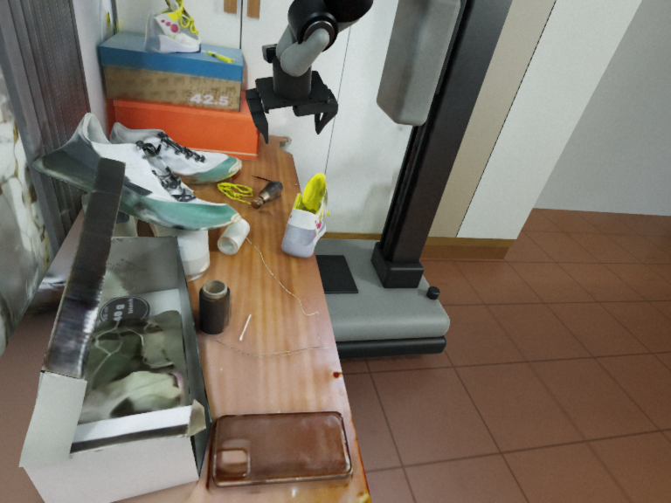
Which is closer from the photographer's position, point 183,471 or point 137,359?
point 183,471

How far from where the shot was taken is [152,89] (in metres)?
1.038

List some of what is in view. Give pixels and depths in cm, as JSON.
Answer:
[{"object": "yellow laces", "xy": [233, 196], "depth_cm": 98.7}, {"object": "sneaker", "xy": [169, 33], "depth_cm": 98.6}, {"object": "brown shoe box", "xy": [169, 89], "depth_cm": 104.5}, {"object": "blue lid", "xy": [120, 51], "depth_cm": 97.2}, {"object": "open shoe box", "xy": [145, 465], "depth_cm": 39.6}, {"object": "brown phone case", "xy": [324, 438], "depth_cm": 51.0}]

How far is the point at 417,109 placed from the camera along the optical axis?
3.275 feet

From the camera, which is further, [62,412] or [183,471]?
[183,471]

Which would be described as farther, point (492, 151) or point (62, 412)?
point (492, 151)

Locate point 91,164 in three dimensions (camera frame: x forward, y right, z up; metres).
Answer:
(0.625, -0.373, 0.133)

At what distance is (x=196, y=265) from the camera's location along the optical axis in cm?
72.1

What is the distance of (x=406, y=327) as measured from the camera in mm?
1243

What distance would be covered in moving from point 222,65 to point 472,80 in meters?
0.628

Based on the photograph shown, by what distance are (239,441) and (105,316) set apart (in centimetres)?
26.5

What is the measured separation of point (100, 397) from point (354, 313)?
0.845 m

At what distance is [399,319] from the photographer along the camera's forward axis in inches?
48.87

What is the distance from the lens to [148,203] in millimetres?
620

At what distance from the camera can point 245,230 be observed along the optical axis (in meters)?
0.822

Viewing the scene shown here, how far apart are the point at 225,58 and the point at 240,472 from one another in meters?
0.954

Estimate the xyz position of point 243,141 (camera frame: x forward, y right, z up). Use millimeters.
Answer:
(1152, -260, 311)

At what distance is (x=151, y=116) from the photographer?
1.067 meters
